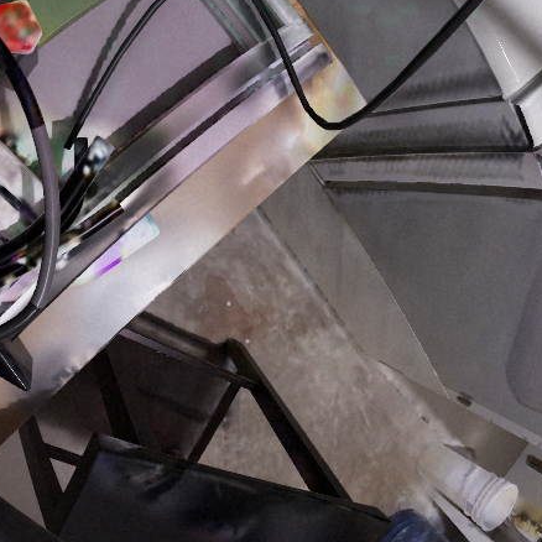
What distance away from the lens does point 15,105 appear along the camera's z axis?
9.83 inches

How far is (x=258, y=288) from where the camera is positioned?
47.81 inches

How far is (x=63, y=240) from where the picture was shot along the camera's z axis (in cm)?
21.7

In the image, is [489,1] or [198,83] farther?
[489,1]

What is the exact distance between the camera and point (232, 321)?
1.20 meters

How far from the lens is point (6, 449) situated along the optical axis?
0.98 metres

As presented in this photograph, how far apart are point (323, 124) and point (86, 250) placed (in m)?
0.16

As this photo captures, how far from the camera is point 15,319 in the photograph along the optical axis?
19.0cm

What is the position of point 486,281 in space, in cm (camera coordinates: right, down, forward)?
(30.6, 1.1, 62.6)

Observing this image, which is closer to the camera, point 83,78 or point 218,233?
point 83,78

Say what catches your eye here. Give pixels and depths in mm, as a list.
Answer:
- white container (480,491): 1369 mm
- black stool (203,537): 497 mm
- laundry appliance (496,269): 588 mm

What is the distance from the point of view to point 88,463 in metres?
0.41

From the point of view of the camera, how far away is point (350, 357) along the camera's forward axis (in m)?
1.40

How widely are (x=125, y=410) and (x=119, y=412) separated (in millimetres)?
16

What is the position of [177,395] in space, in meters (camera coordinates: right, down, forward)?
(-0.236, 0.318, 1.164)

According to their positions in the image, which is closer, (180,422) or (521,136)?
(521,136)

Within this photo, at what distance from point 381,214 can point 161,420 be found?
2.560 feet

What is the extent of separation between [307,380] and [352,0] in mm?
1079
